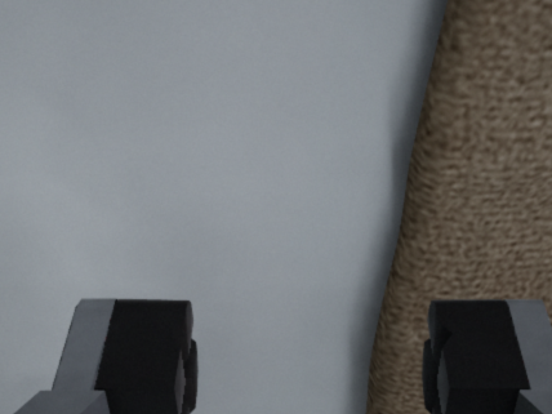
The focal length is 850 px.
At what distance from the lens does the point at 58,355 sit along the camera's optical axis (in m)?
0.253

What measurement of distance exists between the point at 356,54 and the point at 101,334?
0.338 ft

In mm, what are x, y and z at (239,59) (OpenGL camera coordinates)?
(-8, 33, -190)

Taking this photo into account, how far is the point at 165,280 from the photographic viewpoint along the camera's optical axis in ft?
0.764

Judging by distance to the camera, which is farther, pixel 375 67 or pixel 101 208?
pixel 101 208

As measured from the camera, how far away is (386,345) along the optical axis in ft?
0.755

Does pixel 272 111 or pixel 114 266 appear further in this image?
pixel 114 266

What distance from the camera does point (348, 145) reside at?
0.203 metres

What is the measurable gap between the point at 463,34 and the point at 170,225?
90 millimetres

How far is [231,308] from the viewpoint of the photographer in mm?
239

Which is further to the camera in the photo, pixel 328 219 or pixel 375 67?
pixel 328 219

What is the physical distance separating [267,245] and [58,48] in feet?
0.238

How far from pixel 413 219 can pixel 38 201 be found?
94mm

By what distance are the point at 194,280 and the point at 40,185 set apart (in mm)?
48

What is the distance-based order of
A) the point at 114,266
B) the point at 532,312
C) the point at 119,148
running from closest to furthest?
the point at 532,312
the point at 119,148
the point at 114,266

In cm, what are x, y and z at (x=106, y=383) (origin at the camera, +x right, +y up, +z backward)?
(-2.0, -2.1, -10.1)

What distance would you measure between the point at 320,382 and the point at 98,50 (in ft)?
0.403

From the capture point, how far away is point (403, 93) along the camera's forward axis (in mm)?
194

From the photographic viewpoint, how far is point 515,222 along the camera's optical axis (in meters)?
0.204

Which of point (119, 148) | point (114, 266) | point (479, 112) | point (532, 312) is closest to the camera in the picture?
point (532, 312)

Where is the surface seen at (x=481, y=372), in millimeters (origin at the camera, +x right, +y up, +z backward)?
(25, -20, -101)

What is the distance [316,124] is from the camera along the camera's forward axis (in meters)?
0.200

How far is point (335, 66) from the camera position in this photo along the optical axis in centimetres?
19.0
